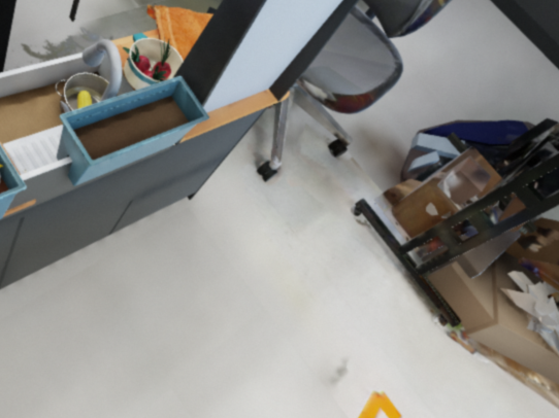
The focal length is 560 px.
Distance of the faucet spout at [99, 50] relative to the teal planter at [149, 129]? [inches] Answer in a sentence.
The segment joining the teal planter at [149, 129] and the faucet spout at [99, 50] has a length of 6.5 inches.
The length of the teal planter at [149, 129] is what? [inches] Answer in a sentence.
The object referred to as the teal planter at [149, 129] is roughly 10.8 inches long.
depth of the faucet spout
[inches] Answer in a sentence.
The distance between the lens and the faucet spout is 39.1 inches.
